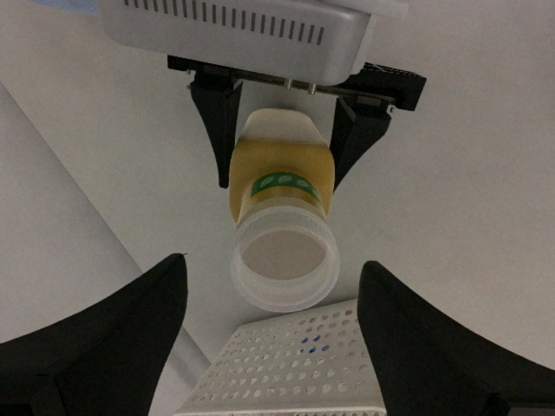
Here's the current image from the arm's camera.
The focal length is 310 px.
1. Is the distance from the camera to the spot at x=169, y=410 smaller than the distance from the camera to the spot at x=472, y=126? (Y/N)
N
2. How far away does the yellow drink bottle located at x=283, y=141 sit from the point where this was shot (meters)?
0.169 m or so.
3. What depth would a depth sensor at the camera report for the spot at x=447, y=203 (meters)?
That's 0.276 m.
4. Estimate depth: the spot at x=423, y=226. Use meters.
The depth is 0.293 m.
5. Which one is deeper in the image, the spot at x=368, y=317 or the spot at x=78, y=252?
My answer is the spot at x=78, y=252.
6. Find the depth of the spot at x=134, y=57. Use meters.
0.325 m or so.
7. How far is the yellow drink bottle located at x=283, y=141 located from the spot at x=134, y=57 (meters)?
About 0.248 m, straight-line.
